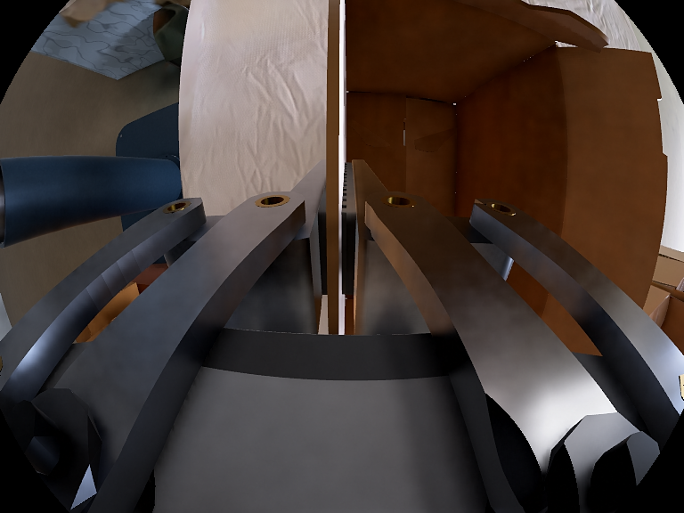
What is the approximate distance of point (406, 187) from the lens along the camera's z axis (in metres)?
0.21

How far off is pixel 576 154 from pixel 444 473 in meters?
0.13

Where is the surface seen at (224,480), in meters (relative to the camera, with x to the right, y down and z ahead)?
(-0.008, 0.015, 0.011)

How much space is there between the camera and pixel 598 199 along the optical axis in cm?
6.8

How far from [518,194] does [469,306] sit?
0.14 metres

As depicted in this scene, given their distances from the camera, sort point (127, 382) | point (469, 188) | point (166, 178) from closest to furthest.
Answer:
1. point (127, 382)
2. point (469, 188)
3. point (166, 178)

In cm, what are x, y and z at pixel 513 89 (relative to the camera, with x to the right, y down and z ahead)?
(10.0, -9.7, 10.4)

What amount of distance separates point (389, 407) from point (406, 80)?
0.20 metres

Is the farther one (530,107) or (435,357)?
(530,107)

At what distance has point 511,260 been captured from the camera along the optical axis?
0.135ft

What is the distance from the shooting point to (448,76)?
13.4 cm

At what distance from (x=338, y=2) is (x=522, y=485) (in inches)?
2.32

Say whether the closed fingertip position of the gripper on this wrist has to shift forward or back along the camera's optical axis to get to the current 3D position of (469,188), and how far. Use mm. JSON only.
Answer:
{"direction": "forward", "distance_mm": 81}

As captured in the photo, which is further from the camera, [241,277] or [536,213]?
[536,213]

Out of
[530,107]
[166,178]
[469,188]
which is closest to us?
[530,107]

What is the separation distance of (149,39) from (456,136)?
122.2cm

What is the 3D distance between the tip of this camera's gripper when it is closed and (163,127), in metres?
0.88

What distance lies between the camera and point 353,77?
0.520ft

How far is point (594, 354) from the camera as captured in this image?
0.07m

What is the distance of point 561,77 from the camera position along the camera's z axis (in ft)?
0.21

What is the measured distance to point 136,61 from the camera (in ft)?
2.19

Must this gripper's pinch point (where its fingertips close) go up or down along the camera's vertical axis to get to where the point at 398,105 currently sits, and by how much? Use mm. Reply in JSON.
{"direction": "up", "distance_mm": 100}

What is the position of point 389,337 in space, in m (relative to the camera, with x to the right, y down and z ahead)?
(0.004, 0.008, 0.023)

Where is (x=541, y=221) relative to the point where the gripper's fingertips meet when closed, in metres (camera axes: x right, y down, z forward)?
(0.099, 0.009, 0.000)

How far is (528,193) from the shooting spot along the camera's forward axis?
4.30 inches

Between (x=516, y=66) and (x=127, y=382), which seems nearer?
(x=127, y=382)

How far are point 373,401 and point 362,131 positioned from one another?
0.21m
